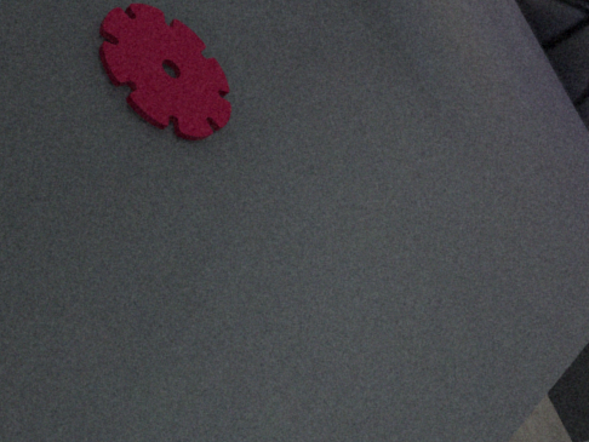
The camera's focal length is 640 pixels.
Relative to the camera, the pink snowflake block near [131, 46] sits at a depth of 13 centimetres.
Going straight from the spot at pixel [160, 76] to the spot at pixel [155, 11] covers 2 centimetres.
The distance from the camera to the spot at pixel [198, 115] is 14 centimetres.
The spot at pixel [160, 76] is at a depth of 14 centimetres.
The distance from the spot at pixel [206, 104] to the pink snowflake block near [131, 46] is 2 centimetres.
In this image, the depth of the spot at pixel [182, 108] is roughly 14 centimetres.
